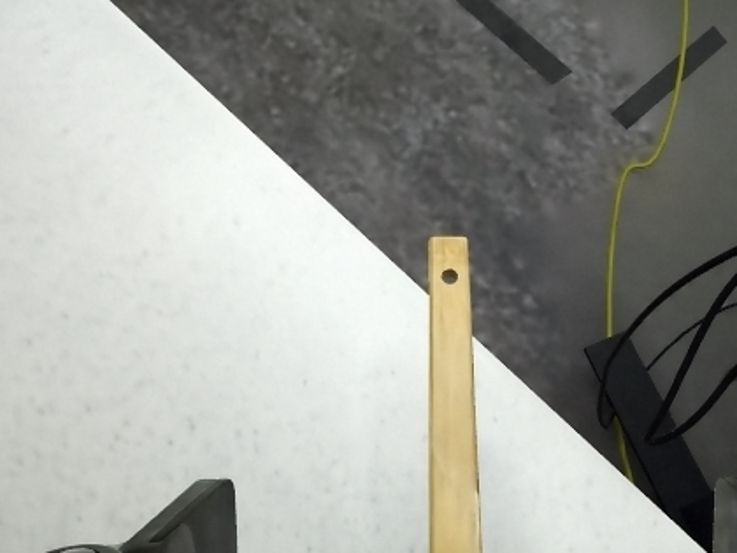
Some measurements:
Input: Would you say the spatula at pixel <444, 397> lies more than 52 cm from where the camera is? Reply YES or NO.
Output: NO
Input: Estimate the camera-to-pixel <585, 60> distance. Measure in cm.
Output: 148.9 cm
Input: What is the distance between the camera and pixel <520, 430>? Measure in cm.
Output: 32.8 cm
